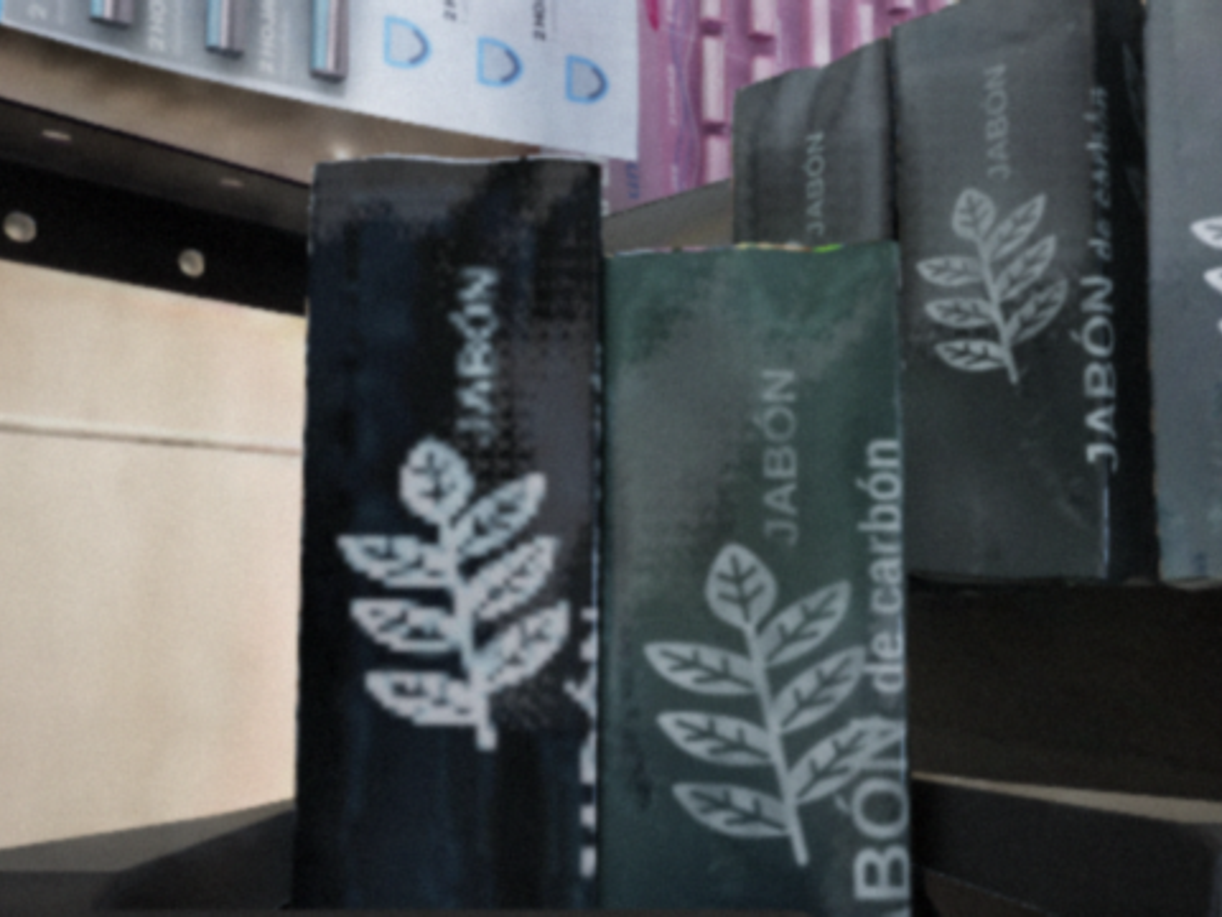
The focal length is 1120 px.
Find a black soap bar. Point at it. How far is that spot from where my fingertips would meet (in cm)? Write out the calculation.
Where the fingertips would meet: at (593, 826), depth: about 15.3 cm
Black soap bar: at (495, 490), depth: about 12.8 cm
Ahead = object depth - fingertip depth = 12.8 - 15.3 = -2.5 cm
Right of the fingertips: about -1.3 cm
Down from the fingertips: about -4.7 cm
Straight-line distance = sqrt(ahead^2 + right^2 + down^2) = sqrt((-2.5)^2 + (-1.3)^2 + (-4.7)^2) = 5.5 cm
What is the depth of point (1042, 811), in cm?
9.9
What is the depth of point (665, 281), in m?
0.130
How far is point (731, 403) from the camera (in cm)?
12.8
